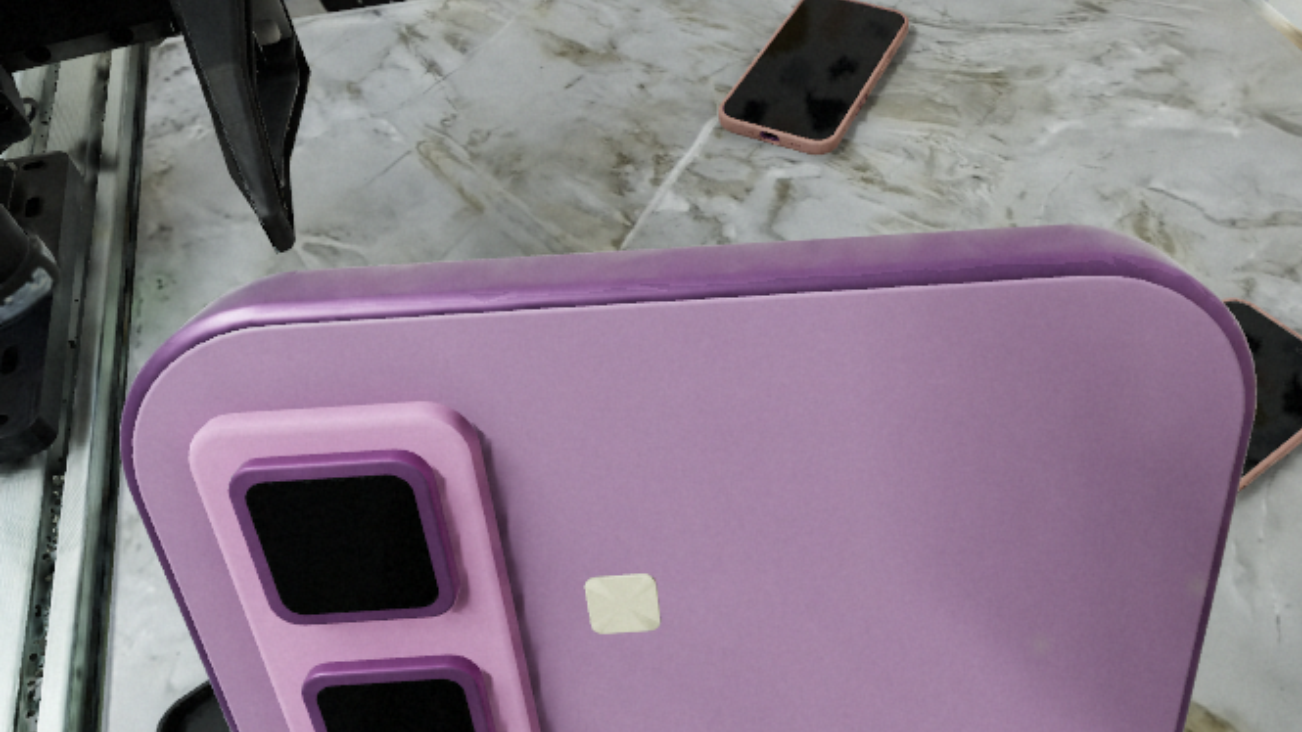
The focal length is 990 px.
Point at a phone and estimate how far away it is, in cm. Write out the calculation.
Location: (940, 535)
Endpoints: (180, 610), (1211, 610)
Apparent span = 1211 - 180 = 1031 px
Physical span ~ 7.1 cm
Distance = focal length * physical span / apparent span = 990 * 7.1 / 1031 = 6.8 cm
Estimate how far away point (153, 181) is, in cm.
55.4
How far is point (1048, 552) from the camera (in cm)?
6.6
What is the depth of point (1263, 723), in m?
0.368
